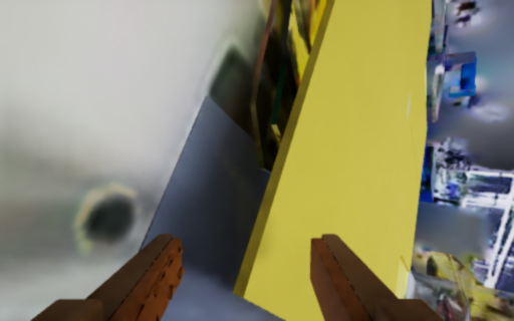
Input: how about point (307,80), up or down from the gripper axis in the gripper cam?
Output: Up, in its own frame.
Input: how about point (287,183), up or down from the gripper axis in the gripper cam?
Output: Up, in its own frame.
Input: how about point (330,13), up or down from the gripper axis in the gripper cam?
Output: Up, in its own frame.
Input: Which way should the end effector shift to line up with point (287,183), left or right?
Output: Right!
